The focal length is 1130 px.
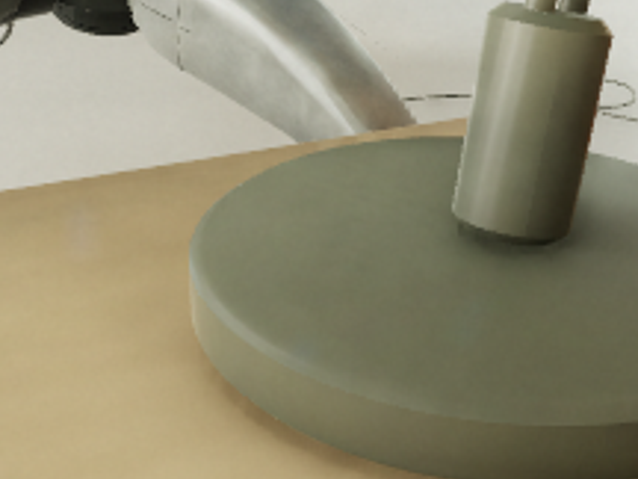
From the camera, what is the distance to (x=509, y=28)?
353 millimetres

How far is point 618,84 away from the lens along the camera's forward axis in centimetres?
226.9

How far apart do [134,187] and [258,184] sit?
0.116m

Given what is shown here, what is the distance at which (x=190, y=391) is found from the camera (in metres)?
0.357

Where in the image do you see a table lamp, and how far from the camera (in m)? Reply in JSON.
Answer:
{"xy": [382, 270], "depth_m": 0.360}

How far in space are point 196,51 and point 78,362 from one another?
49.1cm

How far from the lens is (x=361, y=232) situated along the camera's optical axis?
1.260ft

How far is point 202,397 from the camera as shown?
1.161 ft

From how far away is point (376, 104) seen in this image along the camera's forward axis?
786 millimetres

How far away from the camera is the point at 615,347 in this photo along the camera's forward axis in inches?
12.74

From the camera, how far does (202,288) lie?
354 millimetres

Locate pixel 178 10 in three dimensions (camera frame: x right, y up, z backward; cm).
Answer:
(-10.1, 16.6, -81.9)

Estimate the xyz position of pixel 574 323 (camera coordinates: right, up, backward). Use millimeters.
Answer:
(76, -25, -334)
